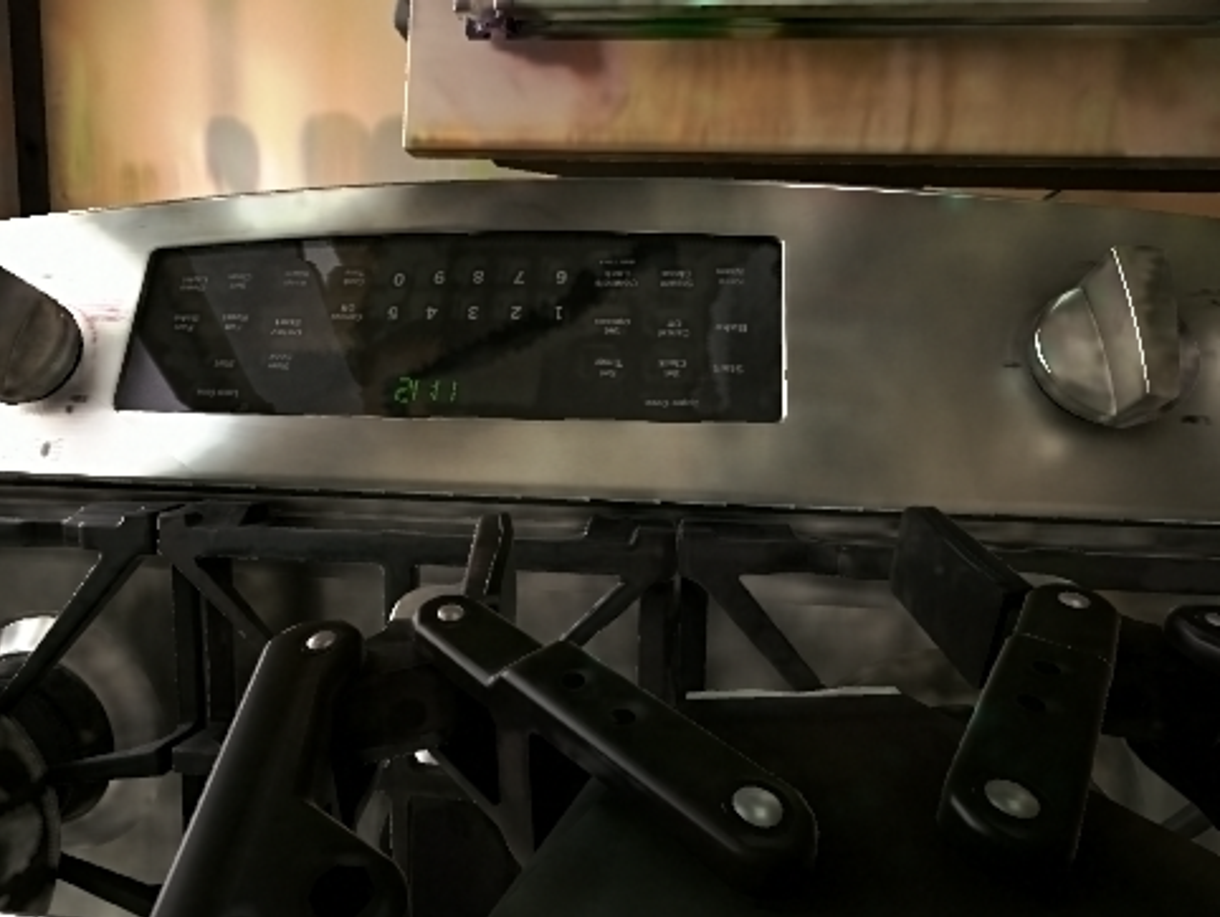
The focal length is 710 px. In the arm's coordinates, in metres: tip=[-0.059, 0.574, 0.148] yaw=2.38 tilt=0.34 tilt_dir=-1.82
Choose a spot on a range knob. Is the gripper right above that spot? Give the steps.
Range knob: at (1117, 378)
Spot straight below the gripper: (689, 485)
Offset right in the image ≈ 0.144 m
Offset up in the image ≈ 0.038 m
Image right, in the arm's axes = (cos(yaw), sin(yaw)) = (cos(2.38), sin(2.38)) = (-0.724, 0.690)
Image up, in the arm's axes = (-sin(yaw), cos(yaw)) = (-0.690, -0.724)
Move = offset right * image right + offset up * image up = 0.144 * (-0.724, 0.690) + 0.038 * (-0.690, -0.724) = (-0.130, 0.072) m
Goal = tip + move = (-0.059, 0.574) + (-0.130, 0.072) = (-0.189, 0.646) m
Distance to move = sqrt((-0.130)^2 + 0.072^2) = 0.149 m
Lined up (within 0.02 m)? 0.149 >= 0.02, so no
